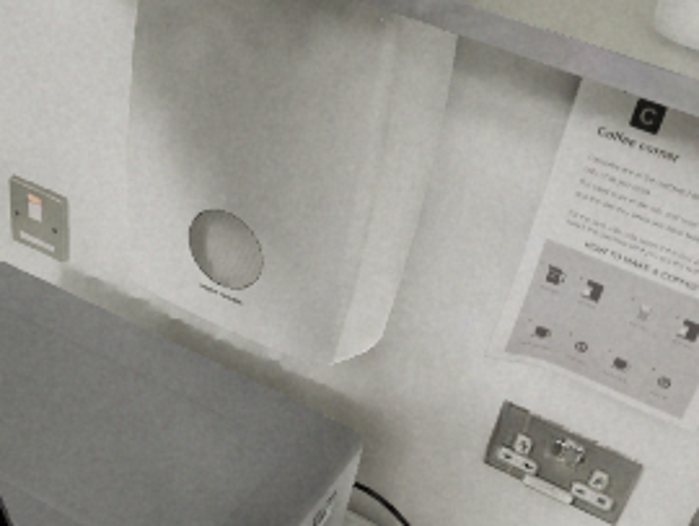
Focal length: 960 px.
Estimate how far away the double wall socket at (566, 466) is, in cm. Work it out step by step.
Real span: about 14.7 cm
Opposite edges: (491, 432), (631, 496)
Span in the image = sqrt((631 - 491)^2 + (496 - 432)^2) = 154 px
Distance from the camera = focal length * real span / span in the image = 960 * 14.7 / 154 = 91.6 cm
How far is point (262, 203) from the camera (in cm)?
81.4
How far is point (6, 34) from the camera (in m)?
1.05
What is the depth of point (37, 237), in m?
1.17
